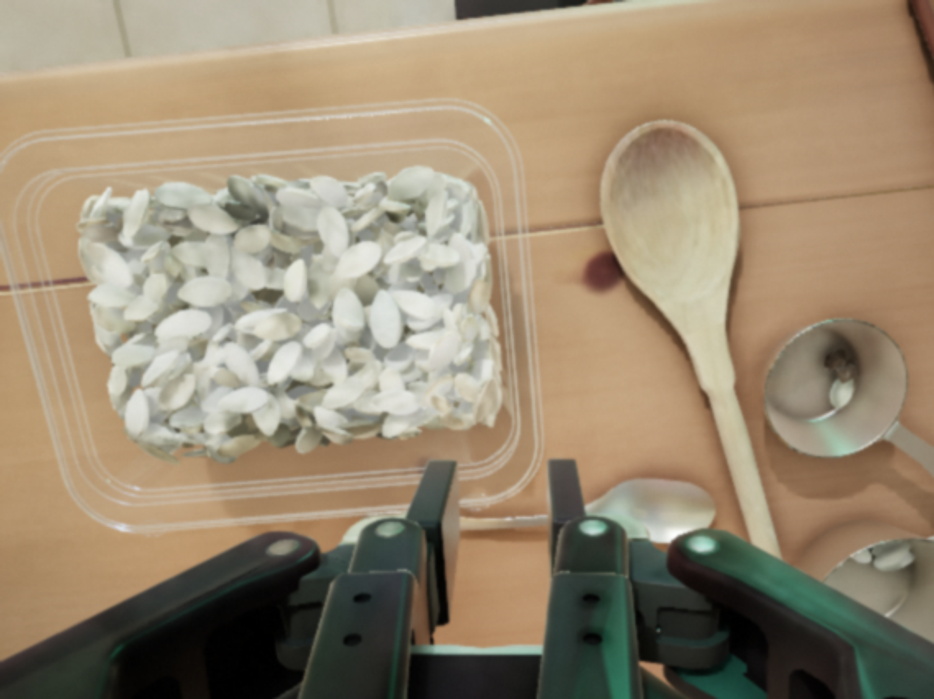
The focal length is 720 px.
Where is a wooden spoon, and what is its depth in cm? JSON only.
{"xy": [691, 246], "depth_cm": 31.0}
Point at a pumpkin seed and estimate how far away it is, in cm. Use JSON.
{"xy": [212, 289], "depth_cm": 26.8}
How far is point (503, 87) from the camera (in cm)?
29.7
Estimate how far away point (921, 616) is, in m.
0.355
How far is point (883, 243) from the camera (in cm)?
31.9
